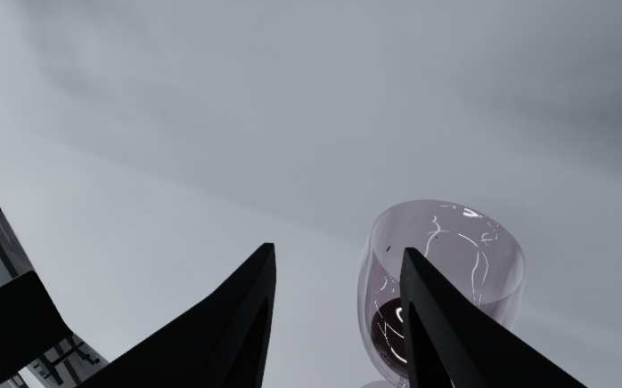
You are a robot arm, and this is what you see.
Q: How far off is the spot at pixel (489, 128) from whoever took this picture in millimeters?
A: 195 mm.
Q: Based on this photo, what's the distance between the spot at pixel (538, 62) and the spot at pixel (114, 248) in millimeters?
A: 592 mm.
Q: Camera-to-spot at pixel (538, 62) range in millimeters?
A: 169 mm.
